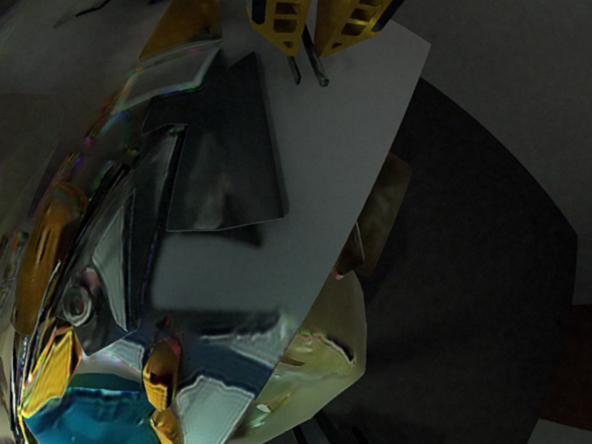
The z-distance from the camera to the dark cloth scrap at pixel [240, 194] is 5.1 inches.
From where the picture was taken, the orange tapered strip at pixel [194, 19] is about 5.8 inches away.
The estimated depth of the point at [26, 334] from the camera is 3.1 inches.
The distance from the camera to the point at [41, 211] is 3.4 inches.
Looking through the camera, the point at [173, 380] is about 4.2 inches away.
